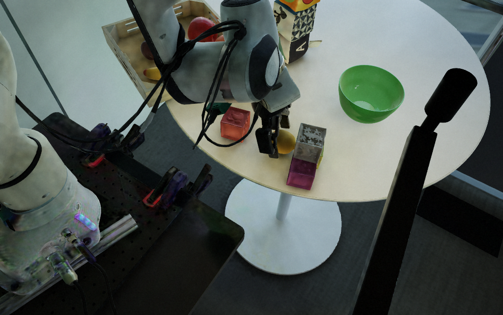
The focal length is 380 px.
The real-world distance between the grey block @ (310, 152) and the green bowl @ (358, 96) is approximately 11.5 inches.
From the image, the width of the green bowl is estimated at 6.2 inches.
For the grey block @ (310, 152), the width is 2.2 inches.
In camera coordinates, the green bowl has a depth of 38.2 inches.
